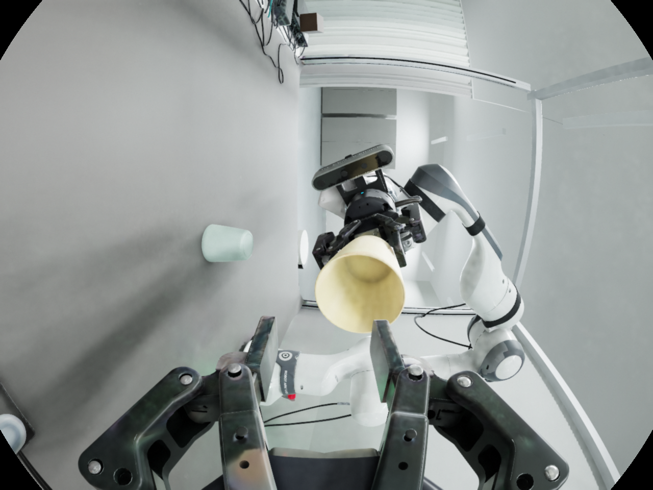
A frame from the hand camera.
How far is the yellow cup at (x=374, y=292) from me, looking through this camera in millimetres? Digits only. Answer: 266
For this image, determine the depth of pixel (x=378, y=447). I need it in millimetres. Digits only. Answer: 570
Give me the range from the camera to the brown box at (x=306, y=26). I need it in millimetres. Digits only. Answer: 770
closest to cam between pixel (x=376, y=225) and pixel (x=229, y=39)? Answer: pixel (x=376, y=225)
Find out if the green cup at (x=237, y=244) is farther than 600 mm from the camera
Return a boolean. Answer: false
